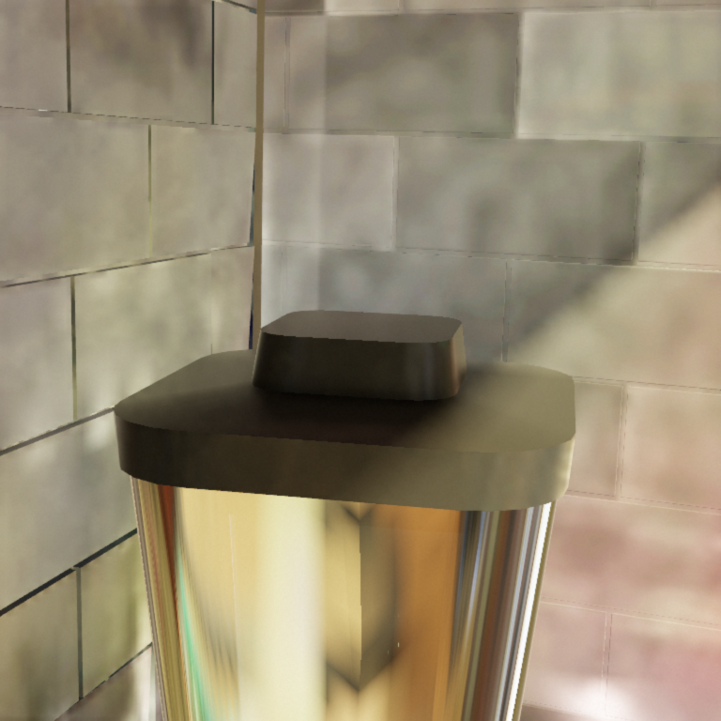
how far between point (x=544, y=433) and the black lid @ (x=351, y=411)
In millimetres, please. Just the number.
46
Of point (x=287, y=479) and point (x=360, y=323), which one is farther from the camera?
point (x=360, y=323)
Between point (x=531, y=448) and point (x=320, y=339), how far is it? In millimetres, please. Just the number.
62
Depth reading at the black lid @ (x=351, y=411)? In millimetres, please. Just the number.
266
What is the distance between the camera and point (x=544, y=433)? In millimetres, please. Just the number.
258
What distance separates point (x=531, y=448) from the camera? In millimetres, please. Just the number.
247
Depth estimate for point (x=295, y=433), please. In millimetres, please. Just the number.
253
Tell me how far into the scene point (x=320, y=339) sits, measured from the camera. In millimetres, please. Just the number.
277
